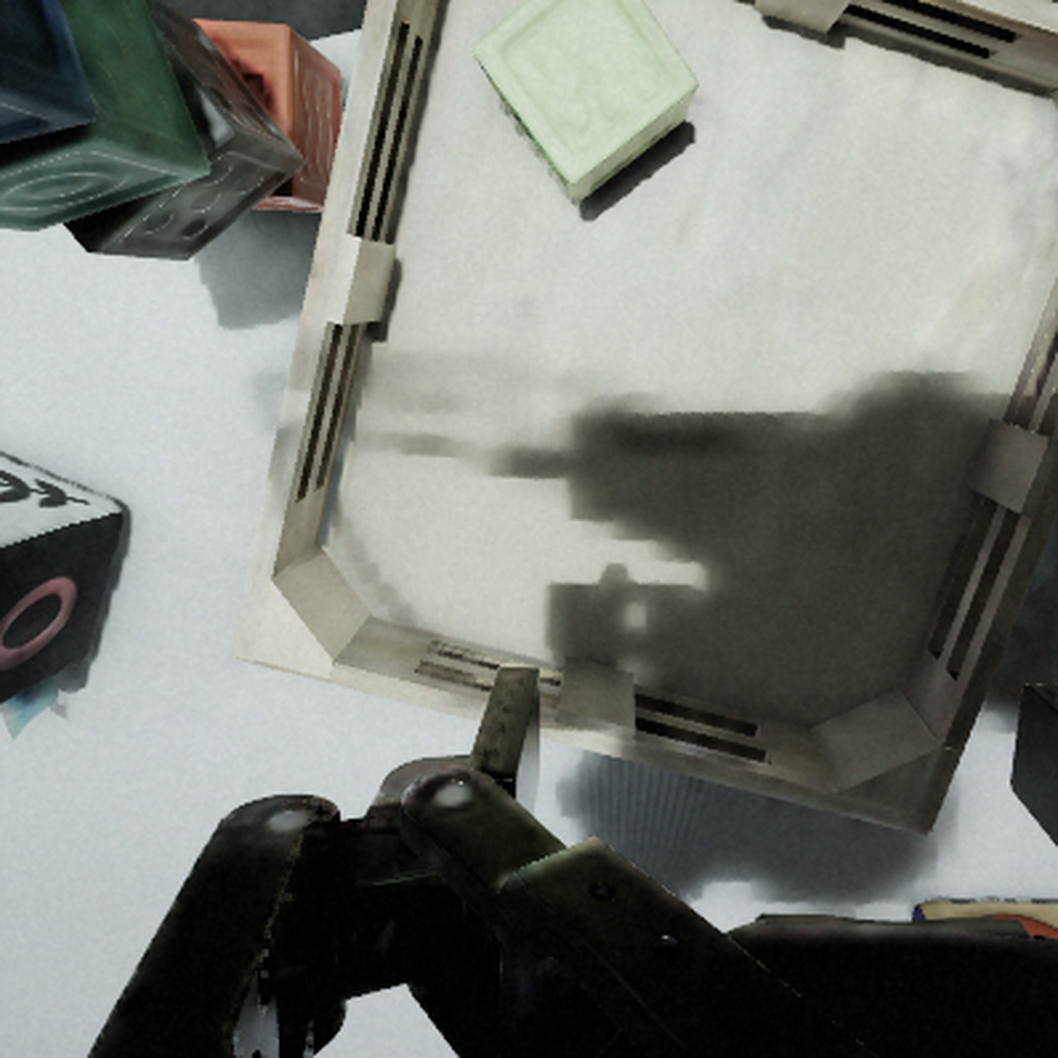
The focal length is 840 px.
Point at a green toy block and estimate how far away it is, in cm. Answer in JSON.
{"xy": [572, 86], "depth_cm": 26.9}
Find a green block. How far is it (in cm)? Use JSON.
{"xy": [105, 166], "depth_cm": 19.3}
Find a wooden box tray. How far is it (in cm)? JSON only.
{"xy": [713, 490], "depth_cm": 34.9}
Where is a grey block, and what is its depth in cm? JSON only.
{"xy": [243, 144], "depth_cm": 23.0}
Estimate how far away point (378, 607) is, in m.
0.357
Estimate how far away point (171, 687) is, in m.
0.367
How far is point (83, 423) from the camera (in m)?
0.343
